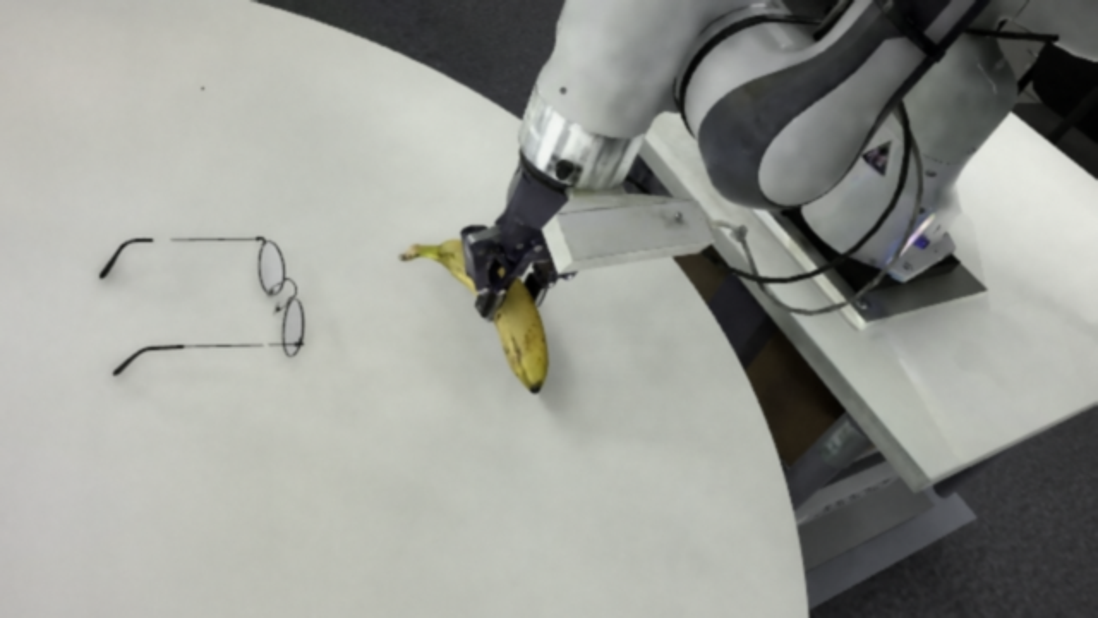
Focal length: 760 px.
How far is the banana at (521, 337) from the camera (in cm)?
67.4
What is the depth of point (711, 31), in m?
0.497
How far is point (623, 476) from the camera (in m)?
0.657
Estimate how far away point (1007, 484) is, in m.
1.957
